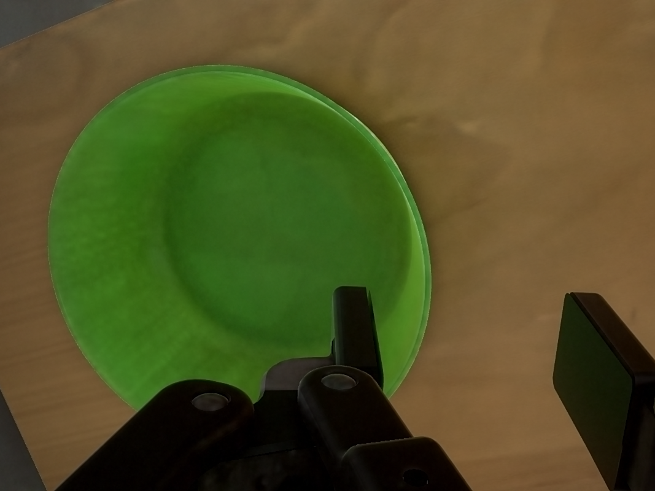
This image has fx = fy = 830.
> Is the spot at column 552, row 145 further back in the scene than the spot at column 154, row 266?
[A] No
[B] Yes
[A] No
> Estimate how far from the lens the spot at column 232, row 204 is.
[A] 5.7 inches
[B] 11.3 inches
[B] 11.3 inches
> Checking: how far is the spot at column 356, row 274 from my camera right now?
[A] 18.1 inches
[B] 29.2 inches
[C] 11.2 inches
[C] 11.2 inches
> If I'm looking through this camera, how far away is the spot at column 441, row 109?
[A] 5.4 inches
[B] 19.7 inches
[C] 10.3 inches
[C] 10.3 inches
> How far apart are the spot at column 393, row 343 and the spot at column 552, row 145 in real space, point to point?
[A] 6.9 inches
[B] 0.6 inches
[C] 1.4 inches
[D] 3.1 inches
[D] 3.1 inches
> Is the spot at column 393, row 343 less than 5 inches from the camera?
[A] Yes
[B] No
[B] No
> What's the camera depth reading for the spot at column 345, row 189?
[A] 10.9 inches
[B] 2.6 inches
[C] 5.3 inches
[A] 10.9 inches
